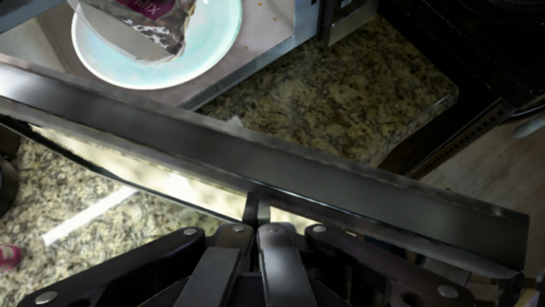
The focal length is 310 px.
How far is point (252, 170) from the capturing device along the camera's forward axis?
6.45 inches

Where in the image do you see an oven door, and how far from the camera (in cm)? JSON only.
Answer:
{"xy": [499, 118], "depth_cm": 48.4}

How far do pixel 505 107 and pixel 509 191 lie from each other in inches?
41.88

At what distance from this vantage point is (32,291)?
1.367 ft

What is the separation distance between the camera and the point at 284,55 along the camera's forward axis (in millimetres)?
510

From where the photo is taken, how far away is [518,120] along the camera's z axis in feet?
1.620

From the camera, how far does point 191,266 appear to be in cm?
11.5

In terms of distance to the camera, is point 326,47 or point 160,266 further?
point 326,47

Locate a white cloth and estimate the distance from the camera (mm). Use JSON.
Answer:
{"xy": [536, 121], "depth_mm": 614}

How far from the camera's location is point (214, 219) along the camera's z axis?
0.440 meters

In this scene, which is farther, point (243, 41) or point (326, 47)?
point (326, 47)

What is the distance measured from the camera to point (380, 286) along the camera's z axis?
9.6 centimetres

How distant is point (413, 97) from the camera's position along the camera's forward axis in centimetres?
49.6

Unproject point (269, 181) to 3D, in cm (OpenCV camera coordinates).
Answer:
(-0.2, 1.4, 16.2)

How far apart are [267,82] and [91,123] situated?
0.366 meters

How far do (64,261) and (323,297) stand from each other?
466 millimetres

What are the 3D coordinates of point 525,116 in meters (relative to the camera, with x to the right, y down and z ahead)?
(0.395, -0.058, 0.490)

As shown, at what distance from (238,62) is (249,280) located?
41.3cm

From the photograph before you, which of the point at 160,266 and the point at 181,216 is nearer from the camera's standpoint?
the point at 160,266
